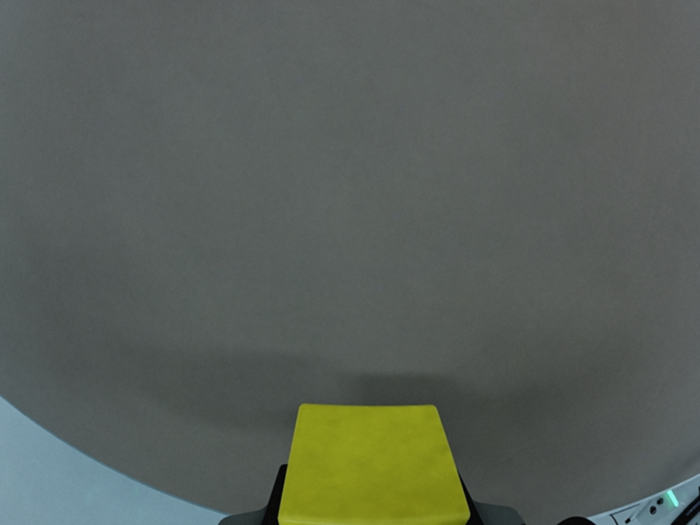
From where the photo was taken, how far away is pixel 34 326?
161 mm

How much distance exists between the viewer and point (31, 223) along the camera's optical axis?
0.456ft

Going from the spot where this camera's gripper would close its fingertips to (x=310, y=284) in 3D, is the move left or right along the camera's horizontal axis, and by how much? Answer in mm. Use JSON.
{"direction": "left", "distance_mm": 24}

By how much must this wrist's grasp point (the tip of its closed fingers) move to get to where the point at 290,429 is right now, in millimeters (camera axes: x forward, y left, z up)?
(72, 41, -18)

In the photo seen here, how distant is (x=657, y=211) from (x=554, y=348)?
108 mm

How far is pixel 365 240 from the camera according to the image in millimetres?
141

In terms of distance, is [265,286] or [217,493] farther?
[217,493]

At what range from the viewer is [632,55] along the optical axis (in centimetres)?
10.8

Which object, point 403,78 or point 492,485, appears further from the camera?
point 492,485

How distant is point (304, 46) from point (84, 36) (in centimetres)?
13.5

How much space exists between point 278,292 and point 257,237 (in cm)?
2.7

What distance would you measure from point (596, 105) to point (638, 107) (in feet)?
0.120

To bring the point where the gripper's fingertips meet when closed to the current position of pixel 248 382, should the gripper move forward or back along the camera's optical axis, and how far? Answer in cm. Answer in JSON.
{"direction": "forward", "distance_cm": 6.2}

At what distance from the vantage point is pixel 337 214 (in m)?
0.138

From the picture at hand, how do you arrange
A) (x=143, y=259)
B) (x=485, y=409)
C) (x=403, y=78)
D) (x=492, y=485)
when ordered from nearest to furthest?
1. (x=403, y=78)
2. (x=143, y=259)
3. (x=485, y=409)
4. (x=492, y=485)

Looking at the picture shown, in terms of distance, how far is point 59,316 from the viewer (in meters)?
0.157

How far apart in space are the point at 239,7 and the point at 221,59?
1.06 inches

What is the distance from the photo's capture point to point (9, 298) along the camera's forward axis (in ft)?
0.510

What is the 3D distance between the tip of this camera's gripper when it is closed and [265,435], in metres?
0.097

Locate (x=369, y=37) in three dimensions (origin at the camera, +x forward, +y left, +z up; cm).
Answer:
(11.6, -0.8, 9.5)

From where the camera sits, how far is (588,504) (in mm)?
219

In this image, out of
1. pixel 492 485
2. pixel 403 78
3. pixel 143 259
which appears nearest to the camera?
pixel 403 78

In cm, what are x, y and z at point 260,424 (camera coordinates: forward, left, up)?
(17.3, 5.3, -9.6)

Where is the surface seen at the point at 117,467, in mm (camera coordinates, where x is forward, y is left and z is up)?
(201, 208, -184)

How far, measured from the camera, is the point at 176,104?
0.124 meters

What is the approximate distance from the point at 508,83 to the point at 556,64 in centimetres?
3.2
